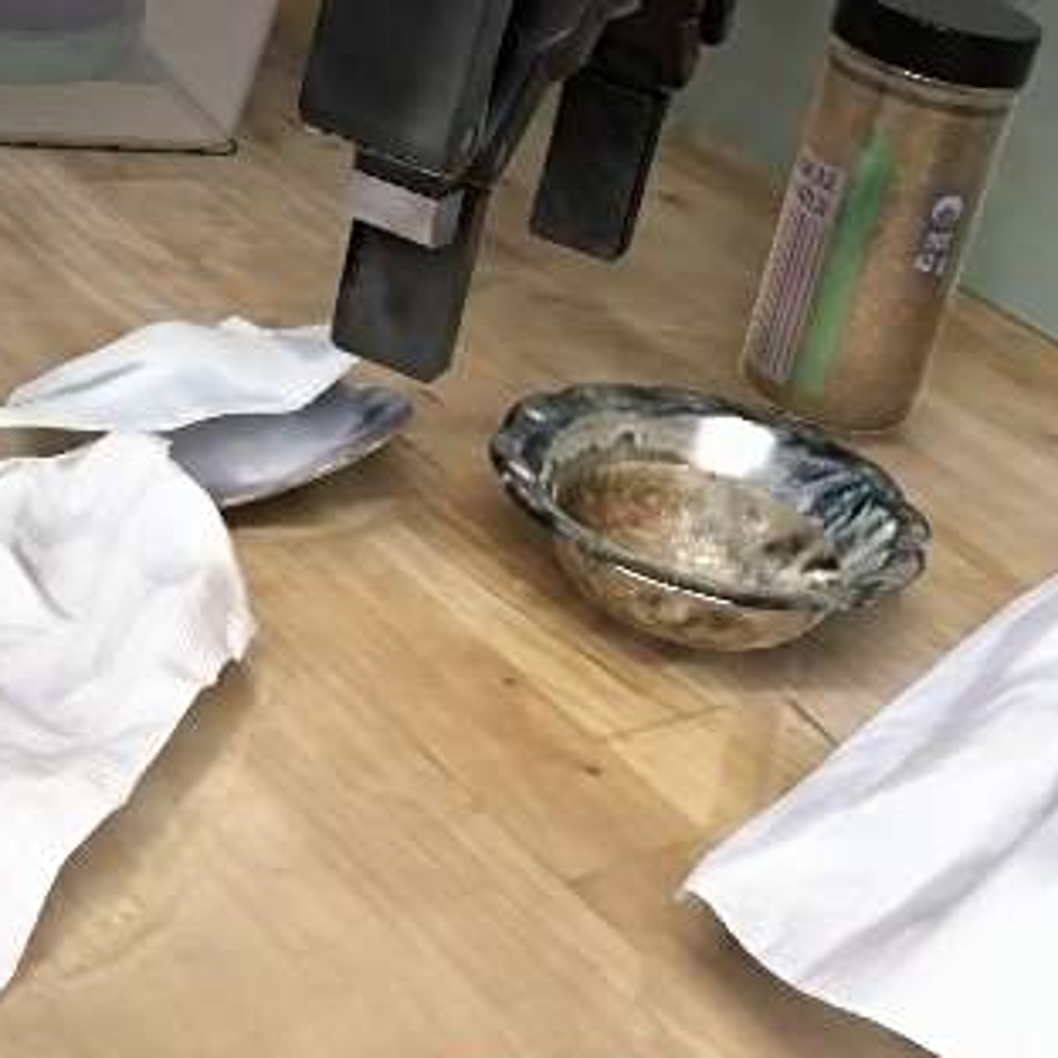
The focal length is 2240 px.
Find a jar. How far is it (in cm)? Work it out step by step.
Location: (886, 296)
Endpoints: (783, 211), (962, 266)
Apparent size = √((962 - 783)² + (266 - 211)²) = 187 px
Physical size ≈ 4.6 cm
Depth = focal length · physical size / apparent size = 2240 · 4.6 / 187 = 55.1 cm
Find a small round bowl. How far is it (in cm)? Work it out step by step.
Location: (662, 554)
Endpoints: (488, 451), (908, 584)
Apparent size = √((908 - 488)² + (584 - 451)²) = 441 px
Physical size ≈ 8.6 cm
Depth = focal length · physical size / apparent size = 2240 · 8.6 / 441 = 43.7 cm
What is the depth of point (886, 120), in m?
0.52
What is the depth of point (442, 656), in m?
0.42
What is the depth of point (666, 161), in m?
0.71
